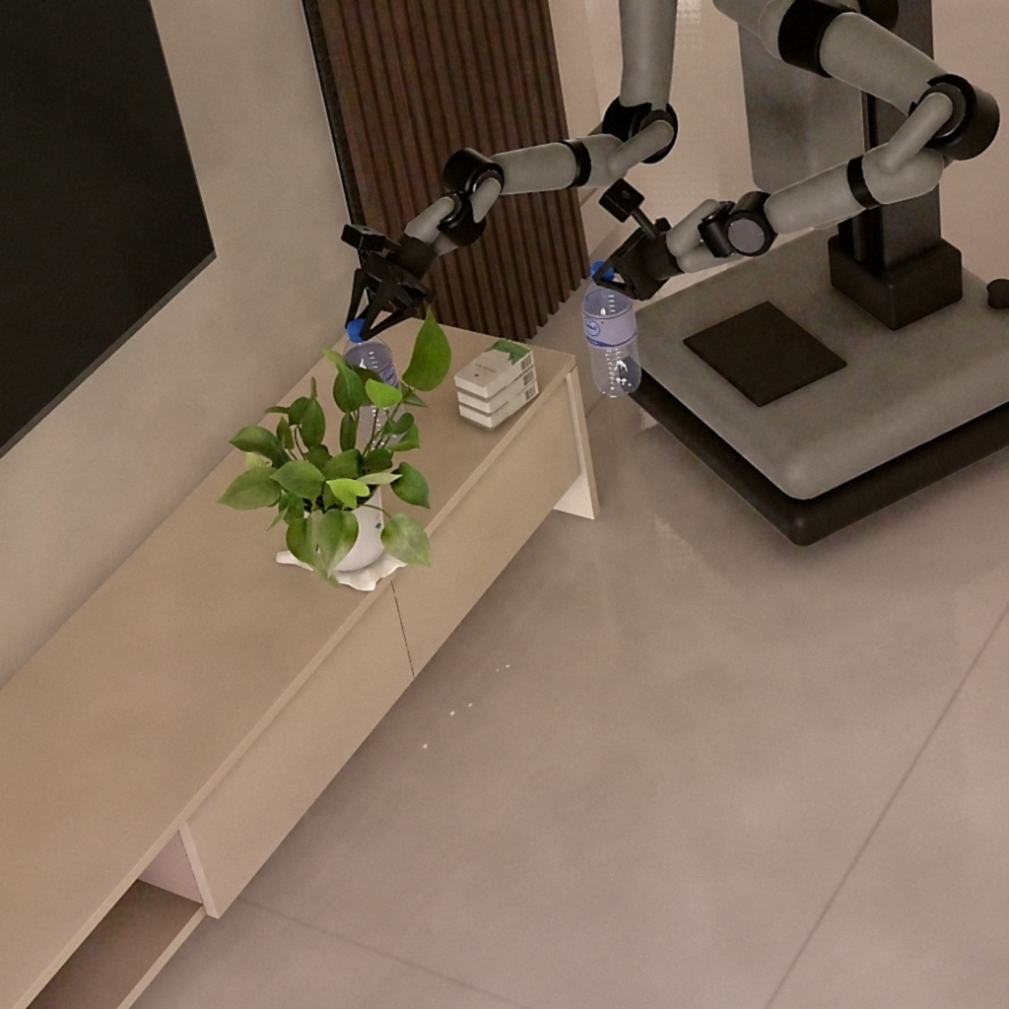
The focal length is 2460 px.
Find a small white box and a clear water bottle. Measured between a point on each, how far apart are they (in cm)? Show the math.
Small white box: at (482, 421), depth ≈ 329.1 cm
Clear water bottle: at (620, 363), depth ≈ 322.4 cm
Difference in the image plane ≈ 19.6 cm
Depth difference = 329.1 - 322.4 = 6.7 cm
Total distance = √(difference in the image plane² + depth difference²) = √(19.6² + 6.7²) = 20.7 cm
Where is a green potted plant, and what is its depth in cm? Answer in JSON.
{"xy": [348, 481], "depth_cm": 289.4}
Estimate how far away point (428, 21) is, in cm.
347.6
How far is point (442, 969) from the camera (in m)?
2.965
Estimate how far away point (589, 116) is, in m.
3.994
